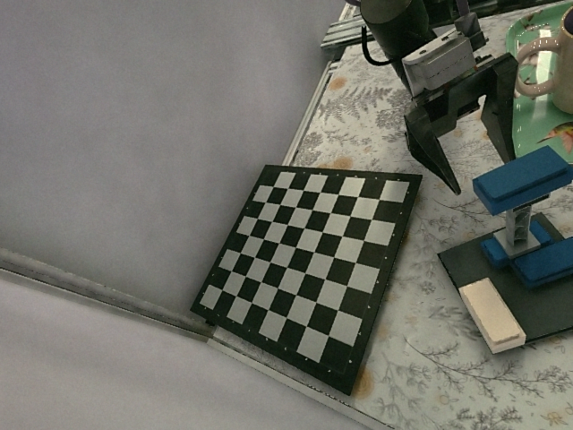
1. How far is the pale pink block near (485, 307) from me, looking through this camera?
337mm
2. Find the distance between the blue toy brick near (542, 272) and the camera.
344mm
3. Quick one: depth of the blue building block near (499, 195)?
273mm
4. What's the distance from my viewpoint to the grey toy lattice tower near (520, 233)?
344mm
